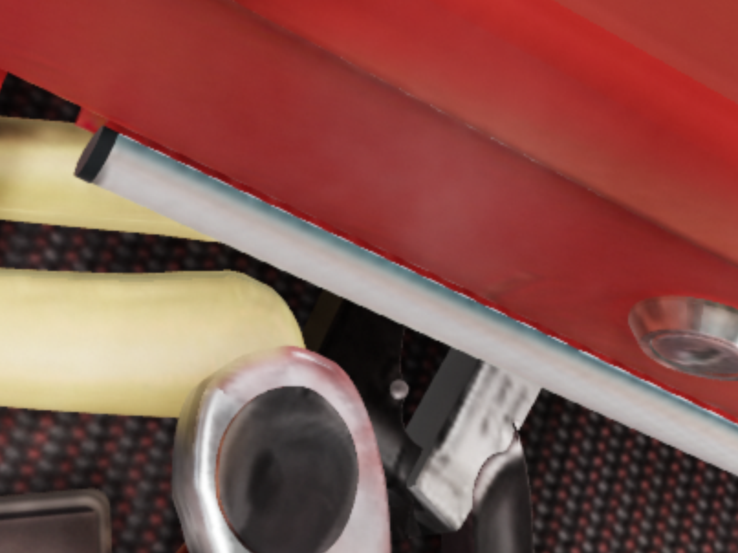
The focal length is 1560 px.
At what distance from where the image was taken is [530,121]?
6.71 inches

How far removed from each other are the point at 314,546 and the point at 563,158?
99mm

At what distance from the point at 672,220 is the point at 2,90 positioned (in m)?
0.149

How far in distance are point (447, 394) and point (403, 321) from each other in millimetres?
65

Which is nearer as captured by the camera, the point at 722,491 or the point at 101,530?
the point at 101,530

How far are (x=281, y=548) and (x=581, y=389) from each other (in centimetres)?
5.4

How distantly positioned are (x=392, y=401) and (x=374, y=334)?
13 mm

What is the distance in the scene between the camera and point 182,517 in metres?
0.253

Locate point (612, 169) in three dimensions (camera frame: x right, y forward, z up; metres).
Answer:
(0.027, 0.175, 0.012)

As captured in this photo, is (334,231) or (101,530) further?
(101,530)

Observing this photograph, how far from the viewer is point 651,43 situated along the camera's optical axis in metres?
0.155

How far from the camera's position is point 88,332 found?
0.259m

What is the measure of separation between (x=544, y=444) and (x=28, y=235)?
11.2 cm

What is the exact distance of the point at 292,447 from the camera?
25.2 cm

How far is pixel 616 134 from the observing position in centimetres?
16.7

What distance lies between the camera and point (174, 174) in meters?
0.214

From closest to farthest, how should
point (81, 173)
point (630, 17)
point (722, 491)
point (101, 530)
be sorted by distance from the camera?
point (630, 17) → point (81, 173) → point (101, 530) → point (722, 491)

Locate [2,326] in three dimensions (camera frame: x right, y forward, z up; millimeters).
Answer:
(-59, 253, -8)

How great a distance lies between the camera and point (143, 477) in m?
0.283

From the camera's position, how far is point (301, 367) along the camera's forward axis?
10.15 inches

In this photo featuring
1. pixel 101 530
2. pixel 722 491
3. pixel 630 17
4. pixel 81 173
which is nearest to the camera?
pixel 630 17

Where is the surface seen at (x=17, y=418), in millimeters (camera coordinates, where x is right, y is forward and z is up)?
(-62, 276, -25)
